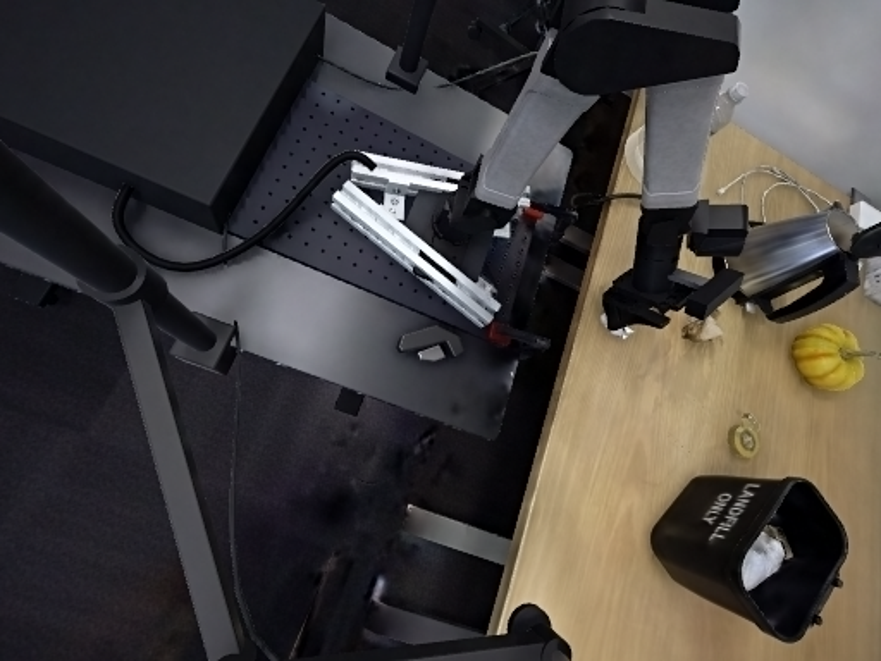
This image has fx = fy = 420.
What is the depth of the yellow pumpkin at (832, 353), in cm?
77.1
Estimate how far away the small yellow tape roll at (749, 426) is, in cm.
78.1
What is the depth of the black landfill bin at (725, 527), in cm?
56.3
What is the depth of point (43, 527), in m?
1.042
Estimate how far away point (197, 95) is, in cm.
53.9
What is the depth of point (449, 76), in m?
1.692
